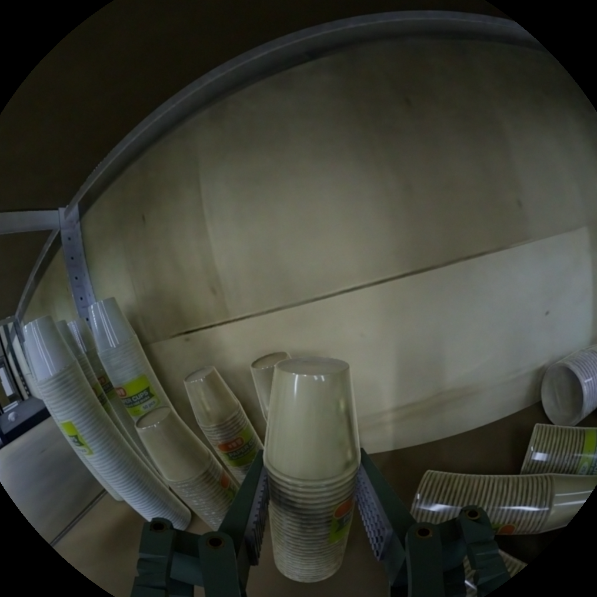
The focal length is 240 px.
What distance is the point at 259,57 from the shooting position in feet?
0.570

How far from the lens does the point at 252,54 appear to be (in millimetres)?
157

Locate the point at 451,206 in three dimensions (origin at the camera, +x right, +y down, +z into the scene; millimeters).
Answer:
(134, -80, 172)

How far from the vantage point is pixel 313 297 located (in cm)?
22.0

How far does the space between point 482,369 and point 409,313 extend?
0.109 meters

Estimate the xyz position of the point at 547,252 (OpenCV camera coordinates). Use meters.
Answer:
(0.254, -0.047, 0.149)

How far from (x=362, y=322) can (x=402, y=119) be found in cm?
19.4

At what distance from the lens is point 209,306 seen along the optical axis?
249 mm

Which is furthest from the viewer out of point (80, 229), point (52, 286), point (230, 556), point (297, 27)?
point (52, 286)

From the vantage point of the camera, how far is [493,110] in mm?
132

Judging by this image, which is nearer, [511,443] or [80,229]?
[511,443]

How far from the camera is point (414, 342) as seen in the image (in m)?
0.205

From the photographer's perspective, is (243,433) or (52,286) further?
(52,286)

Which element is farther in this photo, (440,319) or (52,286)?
(52,286)

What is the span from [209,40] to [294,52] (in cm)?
9.3

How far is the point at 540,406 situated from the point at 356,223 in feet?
1.040

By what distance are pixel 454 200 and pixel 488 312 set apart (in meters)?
0.109

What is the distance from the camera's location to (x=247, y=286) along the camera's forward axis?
0.765 feet

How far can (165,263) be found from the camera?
25.3 cm

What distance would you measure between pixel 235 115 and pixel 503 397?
1.401ft

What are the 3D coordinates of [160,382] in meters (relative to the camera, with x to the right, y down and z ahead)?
(-0.202, 0.124, 0.302)

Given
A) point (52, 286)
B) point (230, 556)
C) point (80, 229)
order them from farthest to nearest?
point (52, 286)
point (80, 229)
point (230, 556)

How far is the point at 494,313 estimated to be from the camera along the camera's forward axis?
0.179 metres
